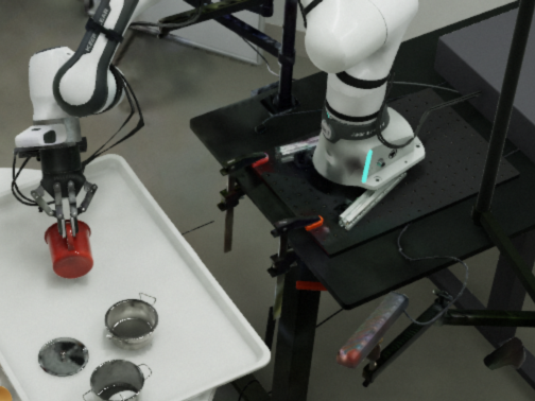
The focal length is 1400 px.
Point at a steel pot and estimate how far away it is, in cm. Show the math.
Position in the image: (108, 378)
Edges: (90, 382), (143, 397)
Span in pixels = √((143 − 90)² + (397 − 382)²) = 55 px
Physical span ≈ 9.9 cm
Depth = focal length × physical span / span in pixels = 1400 × 9.9 / 55 = 252.0 cm
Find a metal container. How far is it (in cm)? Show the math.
Position in the image: (138, 326)
Edges: (106, 326), (158, 319)
Span in pixels = √((158 − 106)² + (326 − 319)²) = 52 px
Physical span ≈ 9.7 cm
Depth = focal length × physical span / span in pixels = 1400 × 9.7 / 52 = 261.2 cm
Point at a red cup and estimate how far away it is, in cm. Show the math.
Position in the image: (67, 257)
Edges: (48, 250), (91, 247)
Span in pixels = √((91 − 48)² + (250 − 247)²) = 43 px
Physical span ≈ 8.1 cm
Depth = focal length × physical span / span in pixels = 1400 × 8.1 / 43 = 263.7 cm
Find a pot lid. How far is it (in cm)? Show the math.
Position in the image: (55, 362)
Edges: (38, 356), (88, 356)
Span in pixels = 88 − 38 = 50 px
Physical span ≈ 9.4 cm
Depth = focal length × physical span / span in pixels = 1400 × 9.4 / 50 = 263.2 cm
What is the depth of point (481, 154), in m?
2.856
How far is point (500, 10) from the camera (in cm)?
321.2
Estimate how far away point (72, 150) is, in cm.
262.6
